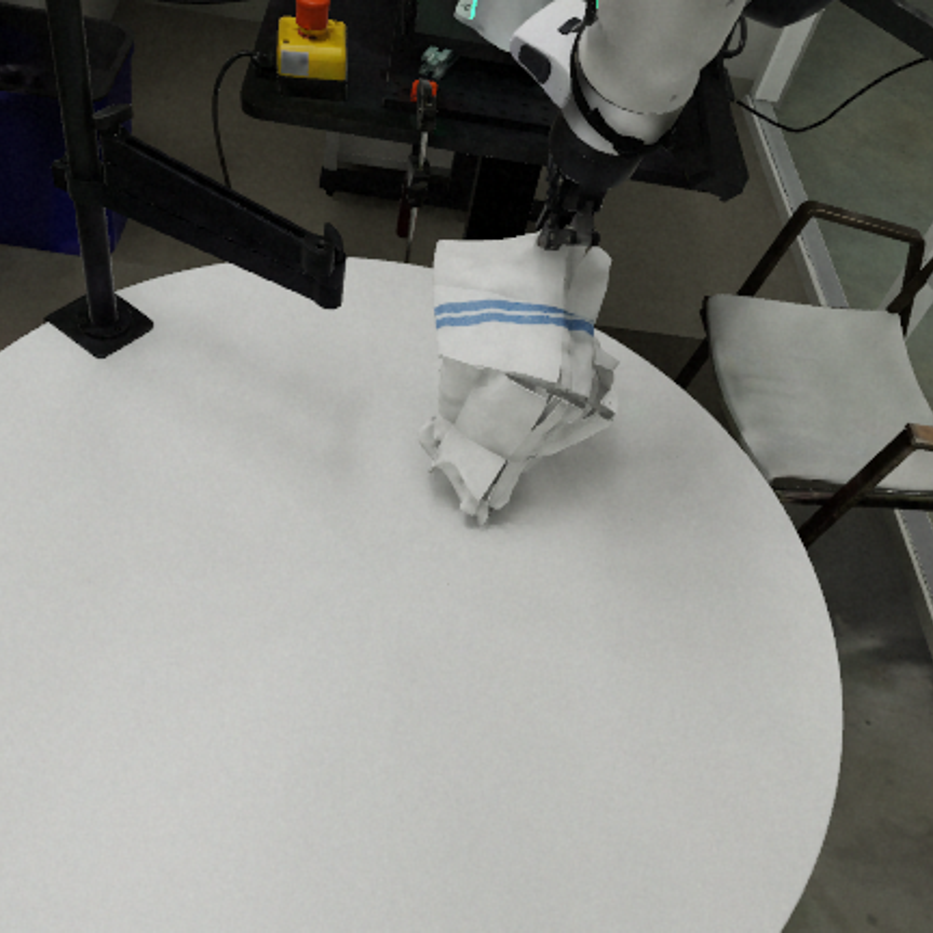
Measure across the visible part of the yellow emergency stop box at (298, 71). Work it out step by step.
Physical span ~ 7.2 cm
Edge pixels: (297, 96), (301, 28)
Apparent span = sqrt((301 - 297)**2 + (96 - 28)**2) = 68 px
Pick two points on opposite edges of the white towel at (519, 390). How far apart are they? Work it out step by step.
Physical span ~ 25.4 cm
Edge pixels: (509, 501), (535, 233)
Apparent span = sqrt((535 - 509)**2 + (501 - 233)**2) = 269 px
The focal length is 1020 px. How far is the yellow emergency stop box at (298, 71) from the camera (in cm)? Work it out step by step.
Depth = focal length * physical span / apparent span = 1020 * 7.2 / 68 = 108.0 cm
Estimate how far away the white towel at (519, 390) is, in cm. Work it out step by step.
Depth = focal length * physical span / apparent span = 1020 * 25.4 / 269 = 96.3 cm
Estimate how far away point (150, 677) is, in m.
0.837
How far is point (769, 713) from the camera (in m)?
0.918
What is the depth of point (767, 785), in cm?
87.3
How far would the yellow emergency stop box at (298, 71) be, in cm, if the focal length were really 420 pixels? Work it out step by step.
Depth = focal length * physical span / apparent span = 420 * 7.2 / 68 = 44.5 cm
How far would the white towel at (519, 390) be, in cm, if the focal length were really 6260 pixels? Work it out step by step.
Depth = focal length * physical span / apparent span = 6260 * 25.4 / 269 = 591.1 cm
